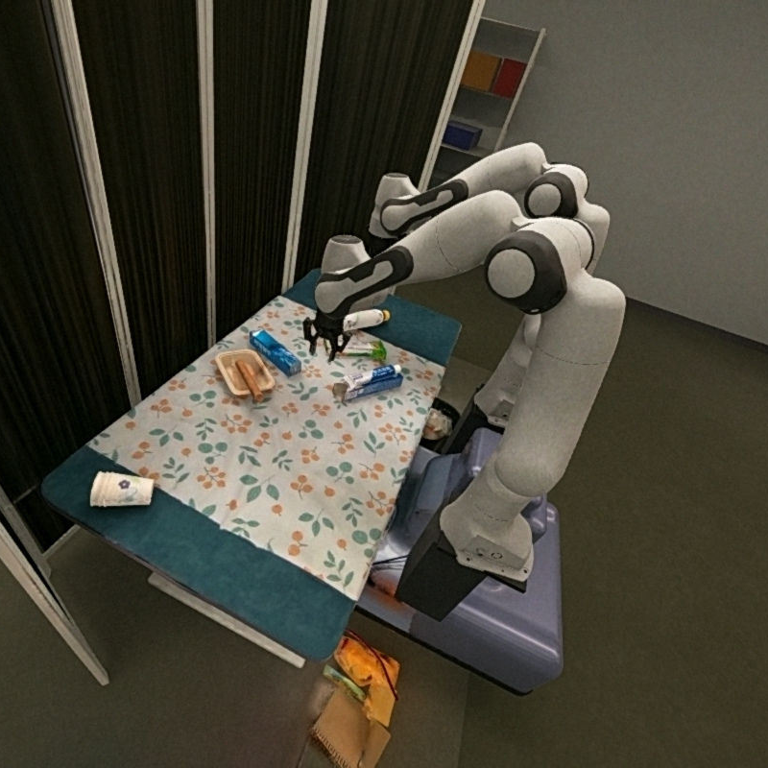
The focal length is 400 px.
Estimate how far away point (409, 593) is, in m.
1.102
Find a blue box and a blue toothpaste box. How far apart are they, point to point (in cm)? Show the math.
Blue box: at (289, 370), depth ≈ 122.5 cm
Blue toothpaste box: at (340, 389), depth ≈ 123.6 cm
Offset across the image ≈ 16.5 cm
Depth offset = 123.6 − 122.5 = 1.1 cm
Distance = √(offset across the image² + depth offset²) = √(16.5² + 1.1²) = 16.5 cm
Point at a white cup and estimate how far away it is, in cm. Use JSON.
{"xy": [122, 492], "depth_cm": 81.5}
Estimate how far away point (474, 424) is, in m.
1.317
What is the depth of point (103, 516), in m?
0.826
